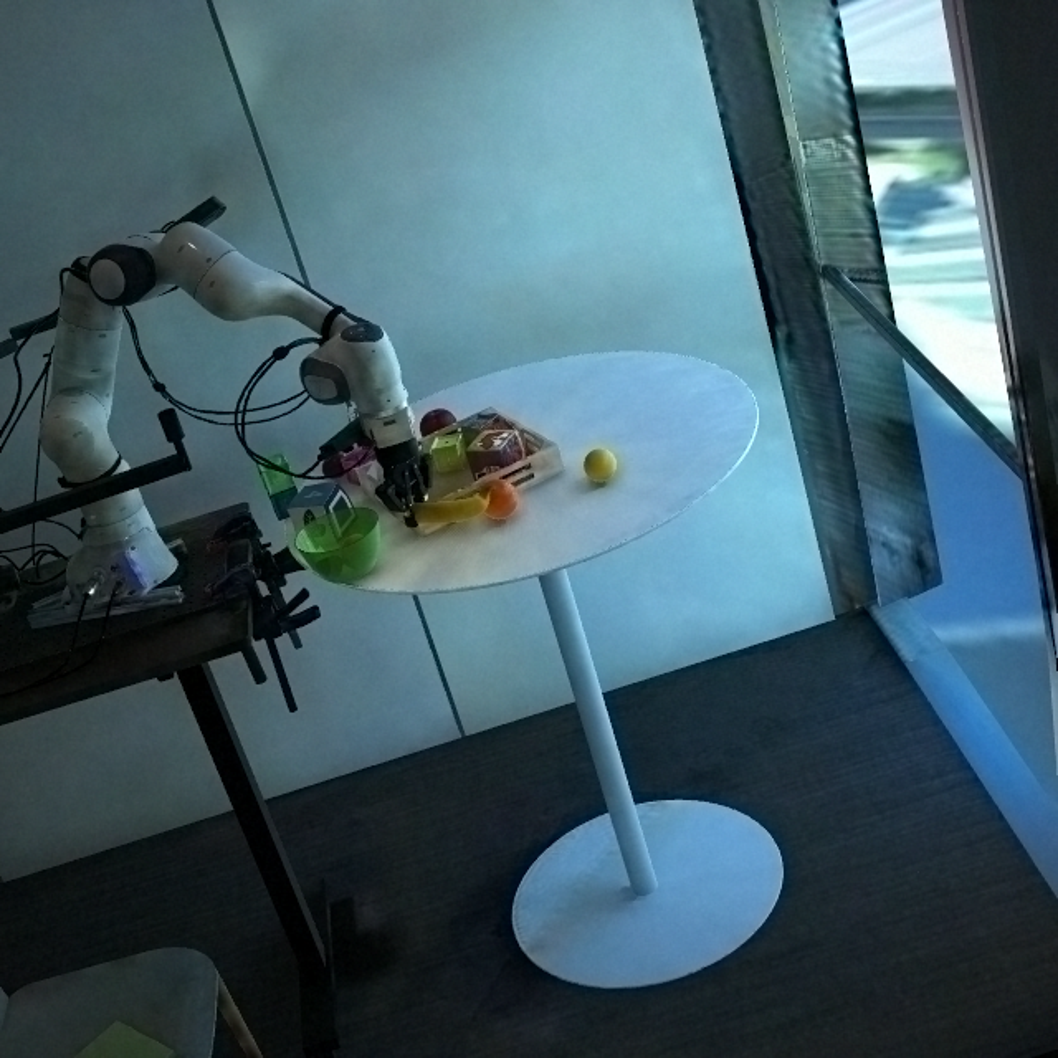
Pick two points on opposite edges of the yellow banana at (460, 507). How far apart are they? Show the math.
Physical size ~ 12.9 cm
Opposite edges: (415, 517), (489, 501)
Size in the image = sqrt((489 - 415)**2 + (517 - 501)**2) = 76 px
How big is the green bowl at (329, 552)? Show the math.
Physical size ~ 13.7 cm
Opposite edges: (307, 563), (378, 527)
Size in the image = sqrt((378 - 307)**2 + (563 - 527)**2) = 80 px
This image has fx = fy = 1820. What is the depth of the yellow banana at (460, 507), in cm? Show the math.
Depth = focal length * physical size / size in the image = 1820 * 12.9 / 76 = 308.9 cm
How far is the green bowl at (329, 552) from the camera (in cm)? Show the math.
Depth = focal length * physical size / size in the image = 1820 * 13.7 / 80 = 311.7 cm
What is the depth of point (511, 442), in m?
3.336
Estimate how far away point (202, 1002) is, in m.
3.289
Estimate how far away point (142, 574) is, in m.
3.352
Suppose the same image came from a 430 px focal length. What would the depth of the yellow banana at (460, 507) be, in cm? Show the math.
Depth = focal length * physical size / size in the image = 430 * 12.9 / 76 = 73.0 cm
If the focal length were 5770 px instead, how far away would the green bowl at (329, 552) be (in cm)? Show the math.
Depth = focal length * physical size / size in the image = 5770 * 13.7 / 80 = 988.1 cm
